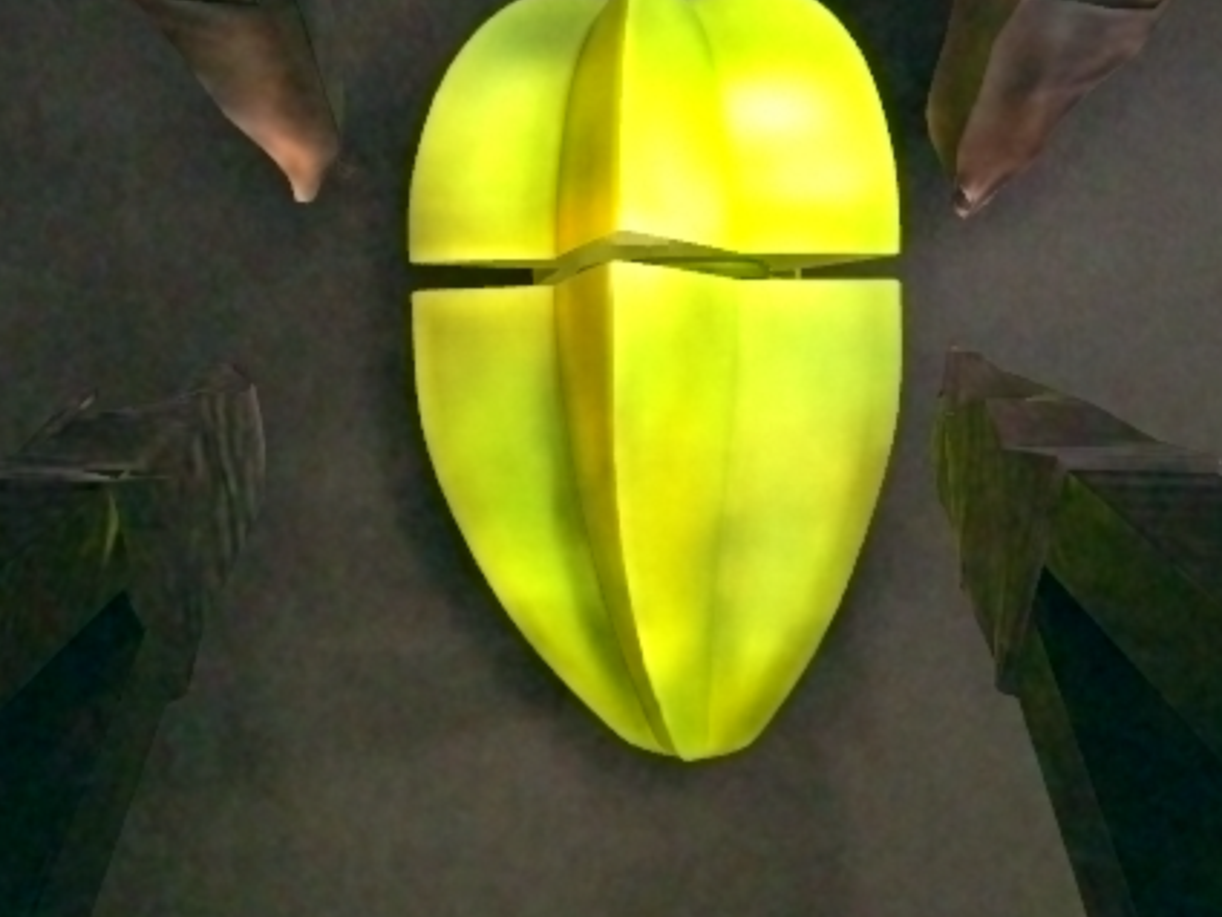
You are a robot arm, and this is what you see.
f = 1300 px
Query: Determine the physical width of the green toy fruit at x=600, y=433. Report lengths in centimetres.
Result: 4.3
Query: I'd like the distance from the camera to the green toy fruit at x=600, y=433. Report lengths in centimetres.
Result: 11.5
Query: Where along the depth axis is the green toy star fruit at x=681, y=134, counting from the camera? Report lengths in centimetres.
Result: 12.0
